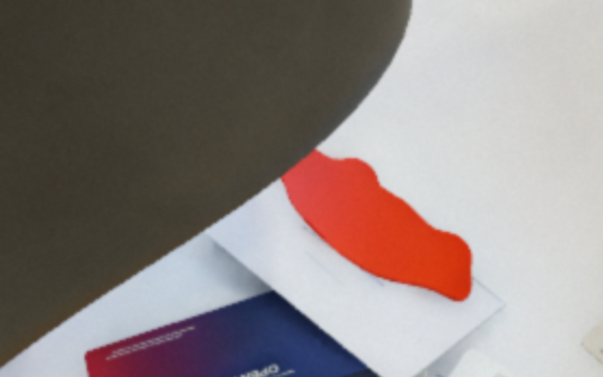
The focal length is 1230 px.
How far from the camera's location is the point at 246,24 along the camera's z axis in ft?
0.767

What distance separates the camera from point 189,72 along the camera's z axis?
0.763ft

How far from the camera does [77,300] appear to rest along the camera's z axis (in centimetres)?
27.0

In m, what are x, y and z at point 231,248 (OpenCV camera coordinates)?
(-0.024, 0.020, 0.413)

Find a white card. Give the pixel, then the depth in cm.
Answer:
(354, 302), 40.5 cm

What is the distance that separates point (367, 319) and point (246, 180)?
13.4 cm

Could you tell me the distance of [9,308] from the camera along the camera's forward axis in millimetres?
254

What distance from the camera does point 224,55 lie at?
236 mm

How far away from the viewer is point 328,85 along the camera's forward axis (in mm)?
276

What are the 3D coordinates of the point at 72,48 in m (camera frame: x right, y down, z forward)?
(-0.039, -0.024, 0.205)

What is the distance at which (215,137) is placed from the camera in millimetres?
256

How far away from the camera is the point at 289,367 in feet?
1.300
